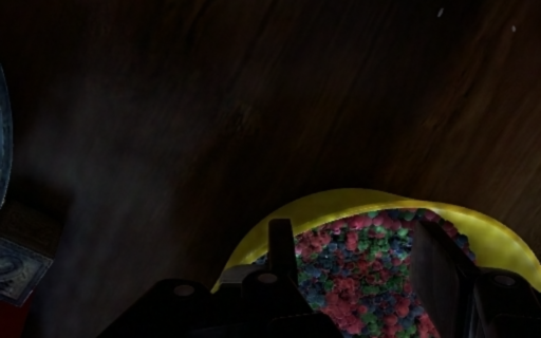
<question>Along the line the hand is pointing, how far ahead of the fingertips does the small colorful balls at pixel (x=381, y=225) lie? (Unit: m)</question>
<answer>~0.070 metres.</answer>
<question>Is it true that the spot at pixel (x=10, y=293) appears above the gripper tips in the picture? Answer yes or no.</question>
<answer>No.</answer>
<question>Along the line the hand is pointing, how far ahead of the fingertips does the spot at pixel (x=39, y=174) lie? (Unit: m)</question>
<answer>~0.078 metres.</answer>
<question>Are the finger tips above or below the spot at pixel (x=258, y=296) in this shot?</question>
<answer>Above.</answer>
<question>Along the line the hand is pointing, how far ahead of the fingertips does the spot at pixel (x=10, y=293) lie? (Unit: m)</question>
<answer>~0.055 metres.</answer>
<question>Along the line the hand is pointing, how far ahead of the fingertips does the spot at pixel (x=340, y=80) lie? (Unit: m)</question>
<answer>~0.093 metres.</answer>
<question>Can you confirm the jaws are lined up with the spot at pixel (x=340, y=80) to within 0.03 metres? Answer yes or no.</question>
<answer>No.</answer>
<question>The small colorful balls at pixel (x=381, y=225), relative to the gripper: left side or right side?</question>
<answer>Right.</answer>
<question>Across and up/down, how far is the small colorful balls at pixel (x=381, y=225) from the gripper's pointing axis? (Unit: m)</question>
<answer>0.027 metres to the right / 0.023 metres down.</answer>
